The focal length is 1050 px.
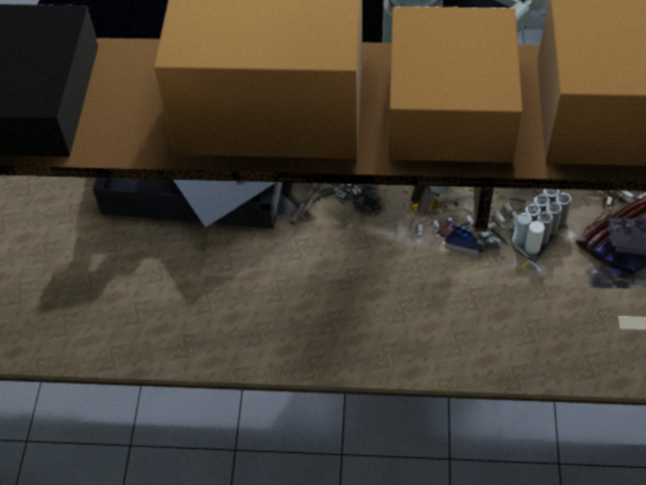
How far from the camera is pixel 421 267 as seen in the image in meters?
2.47

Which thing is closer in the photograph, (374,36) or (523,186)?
(523,186)

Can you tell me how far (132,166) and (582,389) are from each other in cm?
112.8

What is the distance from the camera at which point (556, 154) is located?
1657 millimetres

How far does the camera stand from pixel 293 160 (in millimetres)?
1700

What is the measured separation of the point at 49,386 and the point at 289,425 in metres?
0.75

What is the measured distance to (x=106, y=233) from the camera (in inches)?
100.61

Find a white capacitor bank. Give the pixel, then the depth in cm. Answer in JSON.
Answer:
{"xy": [544, 224], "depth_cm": 242.2}

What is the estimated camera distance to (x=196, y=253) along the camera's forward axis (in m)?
2.51

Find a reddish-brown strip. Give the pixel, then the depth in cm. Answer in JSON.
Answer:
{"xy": [593, 246], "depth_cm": 246.6}

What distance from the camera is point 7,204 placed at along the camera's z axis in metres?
2.62

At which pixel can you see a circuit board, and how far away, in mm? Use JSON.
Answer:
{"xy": [468, 243], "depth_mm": 2473}

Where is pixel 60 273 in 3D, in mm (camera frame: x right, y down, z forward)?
(-624, 74, 2490)

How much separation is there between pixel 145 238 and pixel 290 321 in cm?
43.1

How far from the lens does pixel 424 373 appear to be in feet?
7.56

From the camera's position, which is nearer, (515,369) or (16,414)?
(515,369)

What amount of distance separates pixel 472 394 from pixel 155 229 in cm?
86.1

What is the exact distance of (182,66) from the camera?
1549mm

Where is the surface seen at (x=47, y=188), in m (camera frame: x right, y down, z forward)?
(-0.695, -0.135, 2.643)

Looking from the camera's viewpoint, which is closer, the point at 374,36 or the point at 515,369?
the point at 515,369

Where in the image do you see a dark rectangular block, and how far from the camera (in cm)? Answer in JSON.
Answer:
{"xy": [643, 240], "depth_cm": 243.0}
